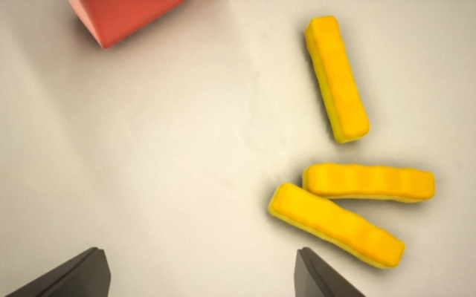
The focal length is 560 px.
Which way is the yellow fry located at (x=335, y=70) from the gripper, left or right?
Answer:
Hmm, right.
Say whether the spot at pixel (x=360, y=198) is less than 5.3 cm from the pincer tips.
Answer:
No
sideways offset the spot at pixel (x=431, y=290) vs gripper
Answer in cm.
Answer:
8 cm to the right or so.
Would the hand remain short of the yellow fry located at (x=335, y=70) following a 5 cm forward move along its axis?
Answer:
Yes
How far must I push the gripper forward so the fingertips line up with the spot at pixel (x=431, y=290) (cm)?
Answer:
5 cm along the approach axis.
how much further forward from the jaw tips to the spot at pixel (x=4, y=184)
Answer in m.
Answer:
Something like 0.07 m.
